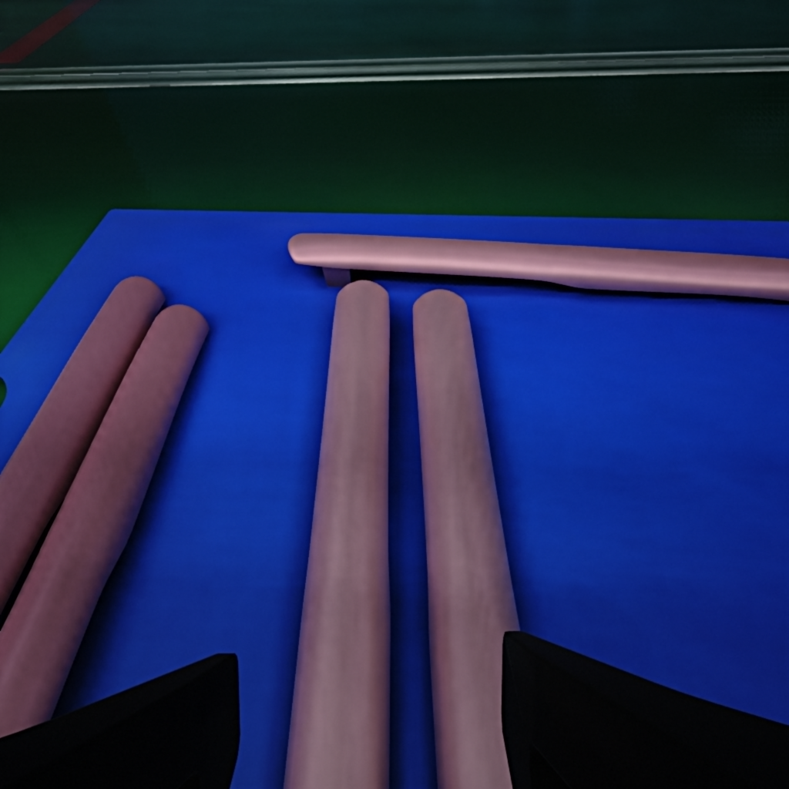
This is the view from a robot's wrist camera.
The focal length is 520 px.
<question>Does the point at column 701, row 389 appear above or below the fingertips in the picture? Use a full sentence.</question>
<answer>In the picture, the point at column 701, row 389 is above the fingertips.</answer>
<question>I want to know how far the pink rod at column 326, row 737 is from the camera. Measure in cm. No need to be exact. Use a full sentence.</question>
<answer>The estimated depth of the pink rod at column 326, row 737 from the camera is 14 centimetres.</answer>
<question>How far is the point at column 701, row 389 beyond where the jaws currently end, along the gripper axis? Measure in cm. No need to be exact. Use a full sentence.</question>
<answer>Depth-wise, along the approach, the point at column 701, row 389 lies in front of the fingers by 16 centimetres.</answer>
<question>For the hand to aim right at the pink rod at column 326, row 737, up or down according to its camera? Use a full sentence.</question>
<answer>In the gripper's camera frame, the direction toward the pink rod at column 326, row 737 is down.</answer>
